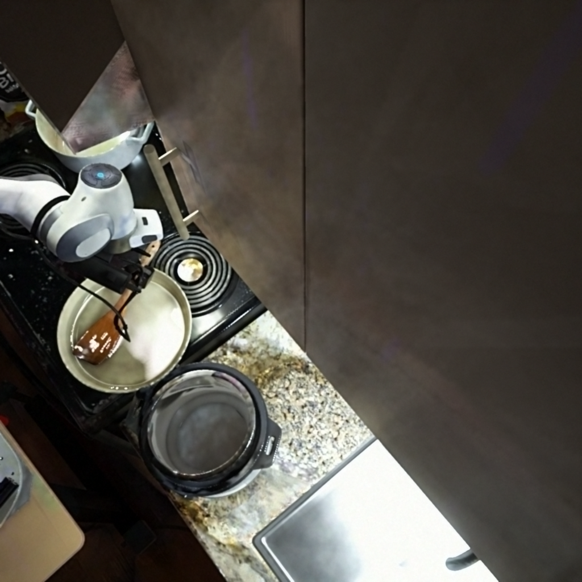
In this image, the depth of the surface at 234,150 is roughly 0.50 meters.
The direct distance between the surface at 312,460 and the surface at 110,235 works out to 0.63 meters.
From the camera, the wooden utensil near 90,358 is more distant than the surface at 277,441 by 0.18 meters.
